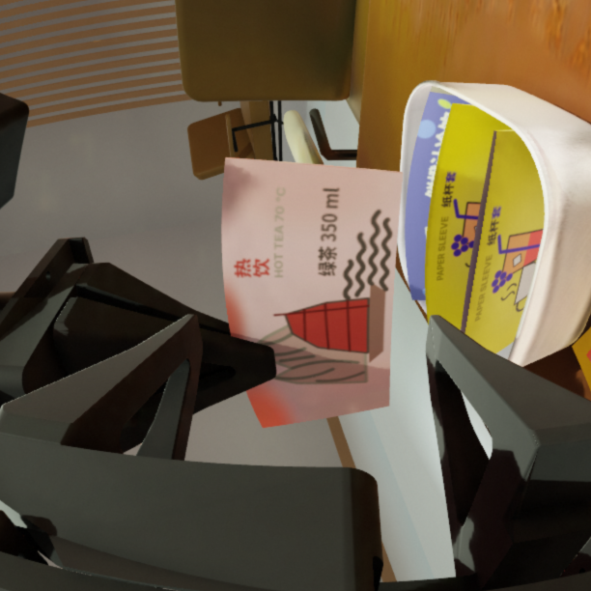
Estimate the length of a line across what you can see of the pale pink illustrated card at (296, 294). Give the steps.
True size ~ 5.9 cm
Endpoints: (224, 291), (392, 300)
Size in pixels = sqrt((392 - 224)**2 + (300 - 291)**2) = 168 px
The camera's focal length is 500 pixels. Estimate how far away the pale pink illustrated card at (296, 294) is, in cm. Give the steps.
Distance from the camera = focal length * true size / size in pixels = 500 * 5.9 / 168 = 17.6 cm
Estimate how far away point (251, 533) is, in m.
0.060
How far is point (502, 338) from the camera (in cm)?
23.2
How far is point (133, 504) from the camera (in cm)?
6.4
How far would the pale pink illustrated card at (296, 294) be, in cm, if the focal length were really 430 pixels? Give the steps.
Distance from the camera = focal length * true size / size in pixels = 430 * 5.9 / 168 = 15.1 cm
